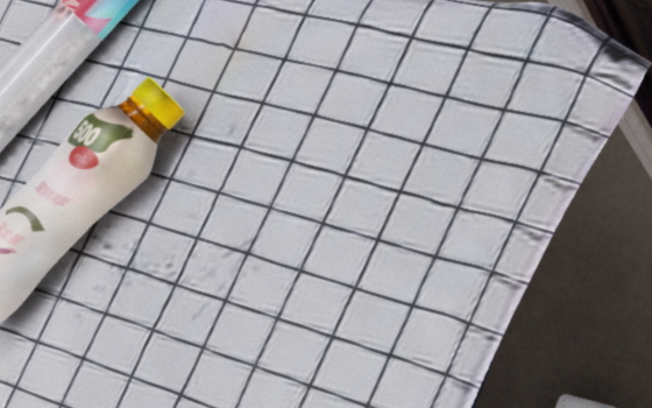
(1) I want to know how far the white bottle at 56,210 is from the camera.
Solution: The photo places the white bottle at 56,210 at a depth of 1.34 m.
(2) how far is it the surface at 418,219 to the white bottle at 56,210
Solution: The direct distance between the surface at 418,219 and the white bottle at 56,210 works out to 0.28 m.
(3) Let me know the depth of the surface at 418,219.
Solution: The photo places the surface at 418,219 at a depth of 1.27 m.
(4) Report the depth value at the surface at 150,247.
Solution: Seen from the camera, the surface at 150,247 lies at a depth of 1.35 m.
